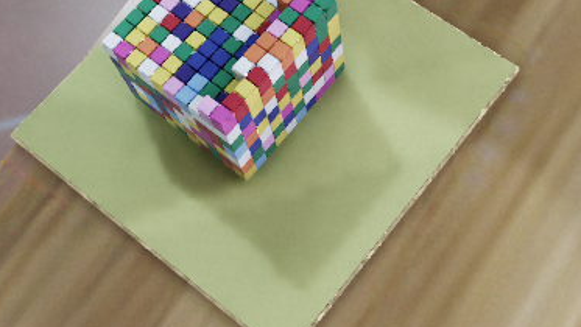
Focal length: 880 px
**Determine whether the multicoloured brick cube at column 214, row 31 is positioned at a distance of less than 20 cm from the camera. Return a boolean.**
False

**how far away is the spot at pixel column 563, row 98 from the camera in this shot
In cm, please. Leave out the unit.**
44.8

**Where along the depth axis is the yellow-green board at column 324, row 221, counting from the camera? In cm, please. Leave out the unit.**
43.4

**What depth would a depth sensor at the camera report for the spot at pixel column 144, row 313? In cm, please. Leave out the unit.**
43.2

**how far the multicoloured brick cube at column 214, row 31 from the yellow-green board at column 324, row 221
In cm, please. Leave out the unit.**
10.7

